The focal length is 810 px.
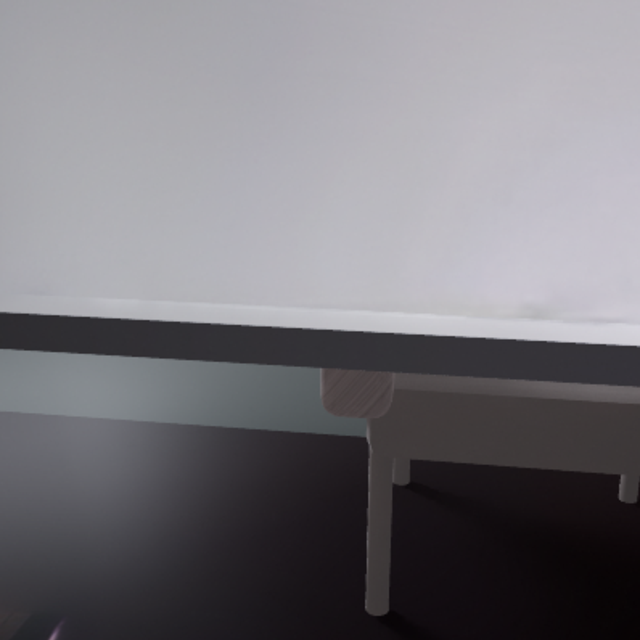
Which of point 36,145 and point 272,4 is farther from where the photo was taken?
point 36,145

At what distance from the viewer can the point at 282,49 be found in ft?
1.65

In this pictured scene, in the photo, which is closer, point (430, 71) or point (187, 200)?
point (430, 71)

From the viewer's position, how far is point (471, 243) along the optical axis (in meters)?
0.50

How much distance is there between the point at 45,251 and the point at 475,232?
286 mm

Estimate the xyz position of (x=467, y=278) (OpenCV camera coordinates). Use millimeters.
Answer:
(92, -26, 505)

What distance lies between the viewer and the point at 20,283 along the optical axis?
1.835ft

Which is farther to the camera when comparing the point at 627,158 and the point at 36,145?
the point at 36,145

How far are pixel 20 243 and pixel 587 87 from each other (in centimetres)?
38.0

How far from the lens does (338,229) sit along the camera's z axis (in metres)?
0.52

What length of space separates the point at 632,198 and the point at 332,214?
0.602ft

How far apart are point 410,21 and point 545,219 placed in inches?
5.66

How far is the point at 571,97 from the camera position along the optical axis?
18.86 inches

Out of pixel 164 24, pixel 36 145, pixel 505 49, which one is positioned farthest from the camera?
pixel 36 145

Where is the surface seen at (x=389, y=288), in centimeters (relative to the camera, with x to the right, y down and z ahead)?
(4.4, -2.0, 51.4)

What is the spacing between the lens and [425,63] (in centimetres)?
48.9

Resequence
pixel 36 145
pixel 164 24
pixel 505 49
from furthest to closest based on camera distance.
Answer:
pixel 36 145
pixel 164 24
pixel 505 49

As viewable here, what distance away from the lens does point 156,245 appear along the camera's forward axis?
540mm

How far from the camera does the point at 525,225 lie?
496 mm

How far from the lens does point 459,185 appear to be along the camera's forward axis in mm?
503

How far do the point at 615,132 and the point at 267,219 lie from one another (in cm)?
21.9

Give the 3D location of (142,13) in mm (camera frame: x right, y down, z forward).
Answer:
(-111, -191, 512)

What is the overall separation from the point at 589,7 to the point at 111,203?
12.65 inches
